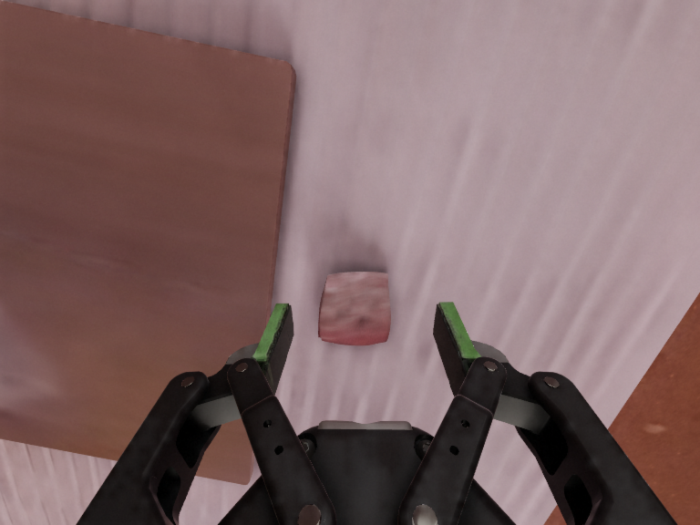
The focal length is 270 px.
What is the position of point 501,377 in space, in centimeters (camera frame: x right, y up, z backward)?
(5.5, -4.2, -9.7)

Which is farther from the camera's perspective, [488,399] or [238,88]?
[238,88]

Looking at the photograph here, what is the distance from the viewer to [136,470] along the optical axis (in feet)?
0.244

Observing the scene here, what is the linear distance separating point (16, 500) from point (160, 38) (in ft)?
1.639

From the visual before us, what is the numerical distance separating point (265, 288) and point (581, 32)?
237 mm

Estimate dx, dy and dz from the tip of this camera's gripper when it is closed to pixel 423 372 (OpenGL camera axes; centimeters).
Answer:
(5.3, -6.4, -6.3)

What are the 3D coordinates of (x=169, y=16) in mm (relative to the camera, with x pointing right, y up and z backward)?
(-101, 139, -151)

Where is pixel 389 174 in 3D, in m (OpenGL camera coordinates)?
(0.026, 0.057, -0.173)

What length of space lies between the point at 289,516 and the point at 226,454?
23.9 cm

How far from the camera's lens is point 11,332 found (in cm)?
21.1

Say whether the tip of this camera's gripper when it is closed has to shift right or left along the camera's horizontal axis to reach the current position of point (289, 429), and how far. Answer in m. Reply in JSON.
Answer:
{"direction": "left", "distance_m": 0.025}

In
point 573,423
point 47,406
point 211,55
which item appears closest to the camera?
point 573,423

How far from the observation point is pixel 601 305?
19.5 cm

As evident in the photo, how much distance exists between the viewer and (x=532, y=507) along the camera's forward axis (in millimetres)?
268

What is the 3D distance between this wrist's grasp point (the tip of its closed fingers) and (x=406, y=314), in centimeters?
6.1

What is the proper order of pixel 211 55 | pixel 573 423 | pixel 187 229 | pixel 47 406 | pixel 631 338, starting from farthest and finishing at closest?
1. pixel 47 406
2. pixel 631 338
3. pixel 187 229
4. pixel 211 55
5. pixel 573 423

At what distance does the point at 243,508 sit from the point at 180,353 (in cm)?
17.8

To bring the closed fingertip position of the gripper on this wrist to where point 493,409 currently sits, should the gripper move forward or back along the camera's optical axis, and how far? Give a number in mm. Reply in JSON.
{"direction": "back", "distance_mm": 71}

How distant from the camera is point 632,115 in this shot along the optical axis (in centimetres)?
15.6

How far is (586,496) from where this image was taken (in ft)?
0.264

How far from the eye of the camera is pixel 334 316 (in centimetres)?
18.3

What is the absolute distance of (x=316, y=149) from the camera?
0.169m

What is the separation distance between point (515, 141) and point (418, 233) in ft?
0.259

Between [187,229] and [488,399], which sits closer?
[488,399]

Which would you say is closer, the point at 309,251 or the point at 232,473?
the point at 309,251

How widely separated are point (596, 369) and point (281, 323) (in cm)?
25.0

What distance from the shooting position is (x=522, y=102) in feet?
0.513
